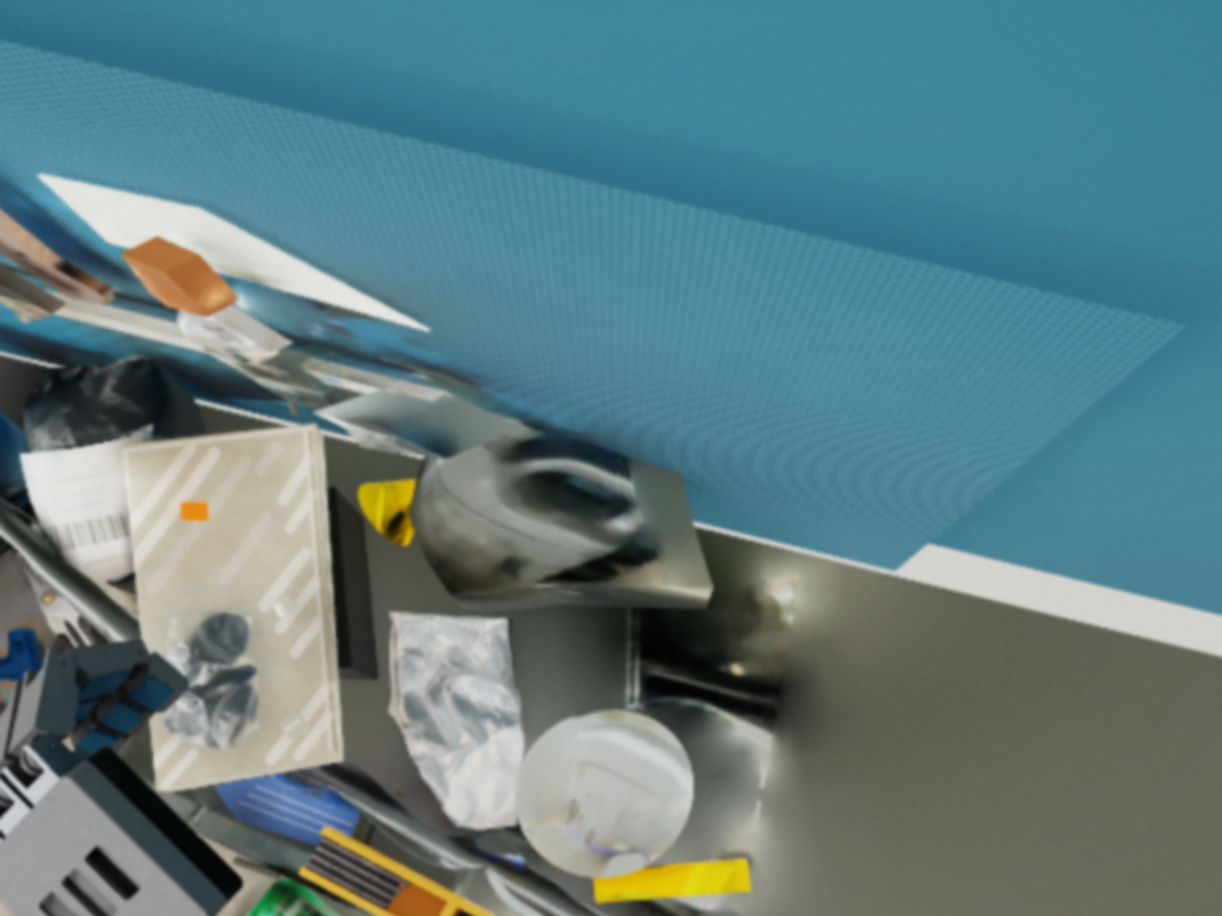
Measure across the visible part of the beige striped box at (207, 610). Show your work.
Actual size ≈ 14.3 cm
Opposite edges: (139, 617), (333, 598)
Size in pixels = √((333 − 139)² + (617 − 598)²) = 195 px
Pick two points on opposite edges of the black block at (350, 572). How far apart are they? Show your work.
Actual size ≈ 14.9 cm
Opposite edges: (345, 497), (358, 679)
Size in pixels = √((358 − 345)² + (679 − 497)²) = 182 px
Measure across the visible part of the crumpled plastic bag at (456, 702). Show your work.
Actual size ≈ 17.5 cm
Opposite edges: (456, 615), (456, 826)
Size in pixels = 826 − 615 = 211 px
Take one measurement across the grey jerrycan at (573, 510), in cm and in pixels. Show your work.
Actual size ≈ 22.3 cm
Opposite edges: (409, 514), (689, 508)
Size in pixels = √((689 − 409)² + (514 − 508)²) = 280 px
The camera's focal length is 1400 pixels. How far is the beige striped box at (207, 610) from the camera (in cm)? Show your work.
Depth = focal length × actual size ÷ size in pixels = 1400 × 14.3 ÷ 195 = 102.7 cm
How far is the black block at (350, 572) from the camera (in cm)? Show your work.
Depth = focal length × actual size ÷ size in pixels = 1400 × 14.9 ÷ 182 = 114.6 cm
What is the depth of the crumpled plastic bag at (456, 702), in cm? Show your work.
Depth = focal length × actual size ÷ size in pixels = 1400 × 17.5 ÷ 211 = 116.1 cm
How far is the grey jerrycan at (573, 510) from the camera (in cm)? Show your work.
Depth = focal length × actual size ÷ size in pixels = 1400 × 22.3 ÷ 280 = 111.5 cm
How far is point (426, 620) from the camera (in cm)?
120.0
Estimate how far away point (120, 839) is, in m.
0.76
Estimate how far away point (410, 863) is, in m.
1.10
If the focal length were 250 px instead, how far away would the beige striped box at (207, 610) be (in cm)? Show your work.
Depth = focal length × actual size ÷ size in pixels = 250 × 14.3 ÷ 195 = 18.3 cm
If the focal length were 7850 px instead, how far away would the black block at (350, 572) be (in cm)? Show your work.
Depth = focal length × actual size ÷ size in pixels = 7850 × 14.9 ÷ 182 = 642.7 cm
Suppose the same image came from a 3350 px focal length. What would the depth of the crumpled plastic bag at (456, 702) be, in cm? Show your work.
Depth = focal length × actual size ÷ size in pixels = 3350 × 17.5 ÷ 211 = 277.8 cm
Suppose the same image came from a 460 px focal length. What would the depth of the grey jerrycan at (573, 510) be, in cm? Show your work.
Depth = focal length × actual size ÷ size in pixels = 460 × 22.3 ÷ 280 = 36.6 cm
